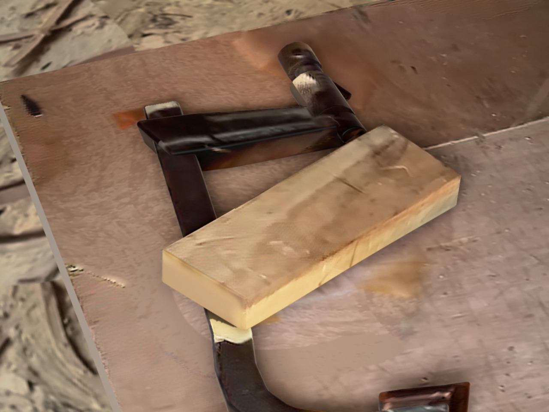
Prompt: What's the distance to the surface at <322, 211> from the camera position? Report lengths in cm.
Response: 108.0

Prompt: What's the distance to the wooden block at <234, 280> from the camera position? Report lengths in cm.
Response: 102.8

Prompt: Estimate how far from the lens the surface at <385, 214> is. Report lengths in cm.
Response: 108.3

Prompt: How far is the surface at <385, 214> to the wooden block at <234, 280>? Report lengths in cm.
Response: 10.2

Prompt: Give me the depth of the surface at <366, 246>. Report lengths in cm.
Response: 107.8

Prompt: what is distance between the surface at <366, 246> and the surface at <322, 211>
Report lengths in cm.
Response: 3.0

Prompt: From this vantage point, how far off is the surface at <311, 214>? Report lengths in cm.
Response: 107.7

